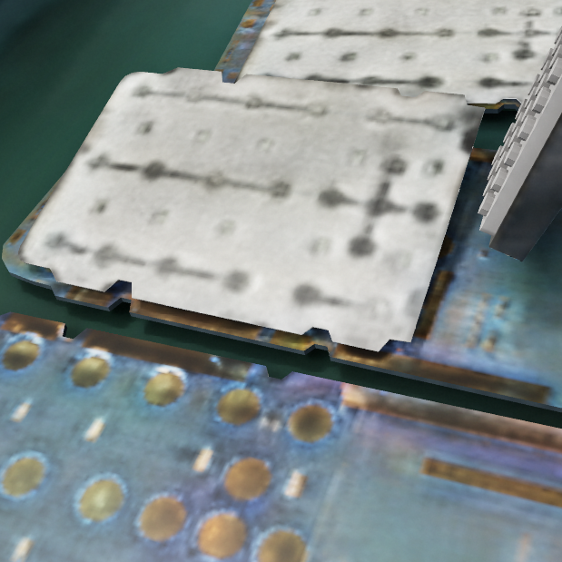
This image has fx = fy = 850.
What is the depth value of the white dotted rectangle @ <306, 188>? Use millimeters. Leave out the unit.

137

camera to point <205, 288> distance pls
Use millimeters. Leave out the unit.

132

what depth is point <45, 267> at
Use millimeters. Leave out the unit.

142

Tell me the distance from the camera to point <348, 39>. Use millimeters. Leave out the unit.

181

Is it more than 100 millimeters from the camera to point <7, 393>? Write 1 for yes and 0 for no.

1

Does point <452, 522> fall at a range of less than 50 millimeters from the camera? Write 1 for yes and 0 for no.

0

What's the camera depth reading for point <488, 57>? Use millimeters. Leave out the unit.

168

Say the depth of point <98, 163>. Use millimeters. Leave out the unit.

152

